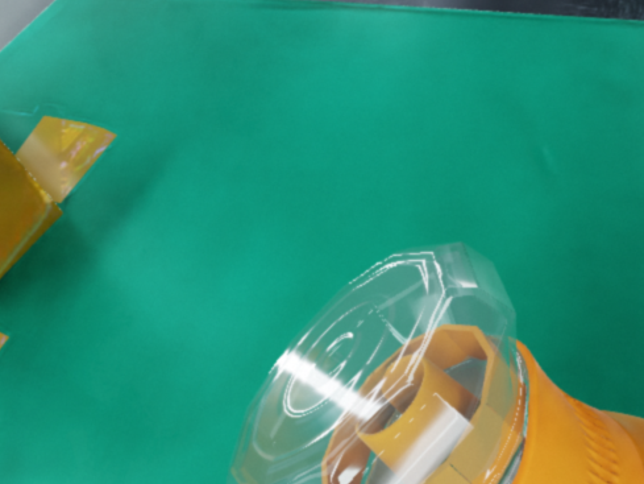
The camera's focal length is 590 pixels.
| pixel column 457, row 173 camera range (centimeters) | 55.0 |
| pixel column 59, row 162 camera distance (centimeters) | 70.2 |
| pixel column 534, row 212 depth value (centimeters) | 50.3 |
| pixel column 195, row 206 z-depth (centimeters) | 61.0 |
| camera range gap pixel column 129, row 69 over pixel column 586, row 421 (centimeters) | 67.3 |
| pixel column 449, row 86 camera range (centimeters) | 62.2 |
